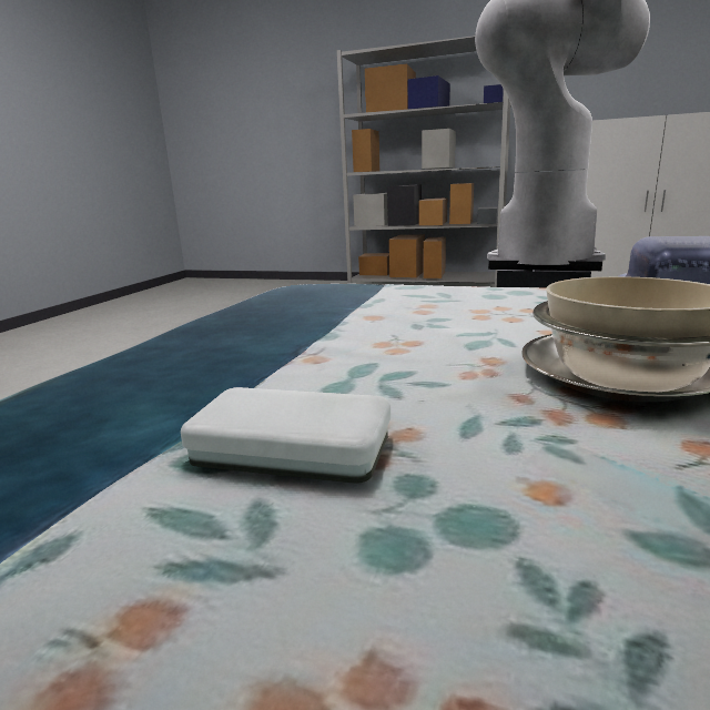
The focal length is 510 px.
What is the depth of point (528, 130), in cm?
77.1
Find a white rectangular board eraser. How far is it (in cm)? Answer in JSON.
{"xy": [241, 432], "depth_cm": 26.3}
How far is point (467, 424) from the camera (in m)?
0.312
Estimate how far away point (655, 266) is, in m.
0.772
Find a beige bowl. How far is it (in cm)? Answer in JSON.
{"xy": [669, 315], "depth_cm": 29.5}
